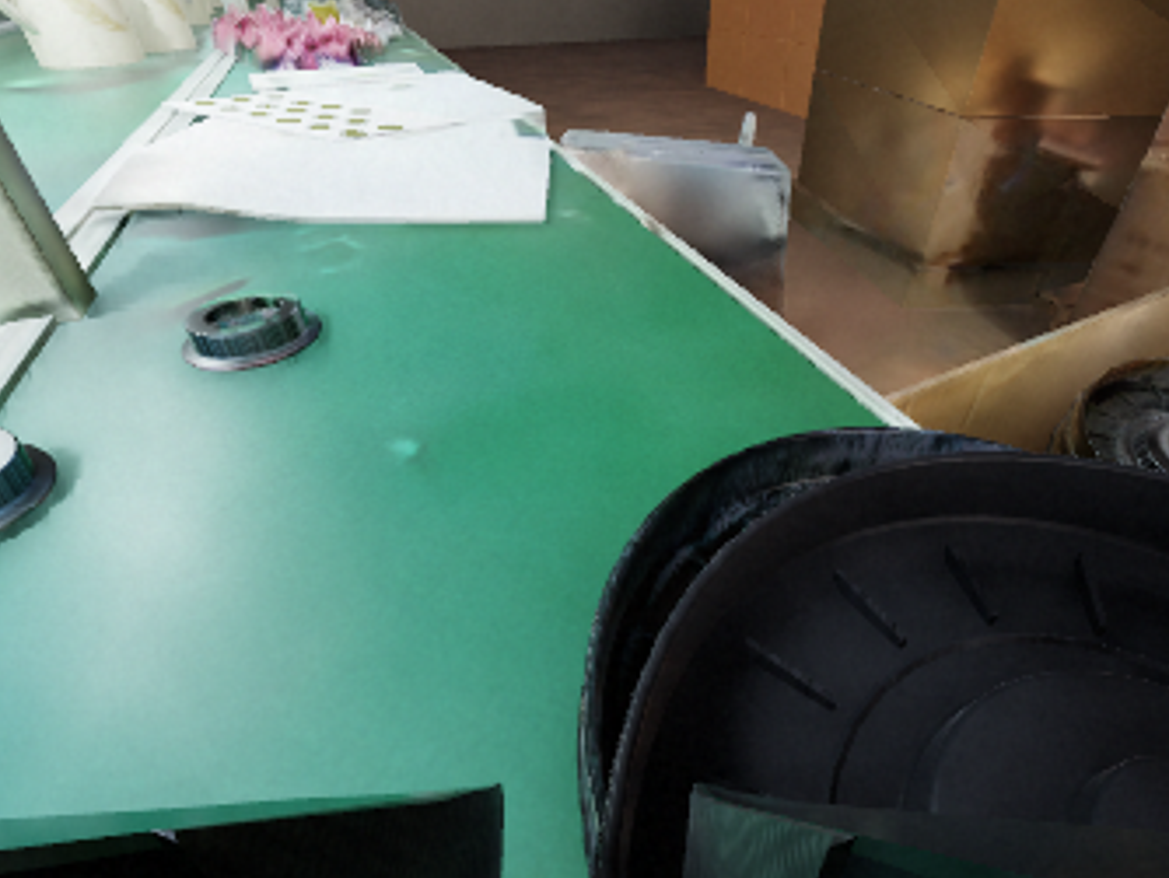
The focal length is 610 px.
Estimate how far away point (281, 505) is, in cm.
20.4
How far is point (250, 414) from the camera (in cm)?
24.4
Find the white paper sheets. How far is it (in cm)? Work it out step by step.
Location: (253, 183)
Opposite edges: (129, 154), (548, 143)
Apparent span = sqrt((548 - 129)^2 + (154 - 143)^2) = 419 px
Physical span ≈ 35.0 cm
Depth = focal length * physical span / apparent span = 610 * 35.0 / 419 = 51.0 cm
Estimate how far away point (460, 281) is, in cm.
34.2
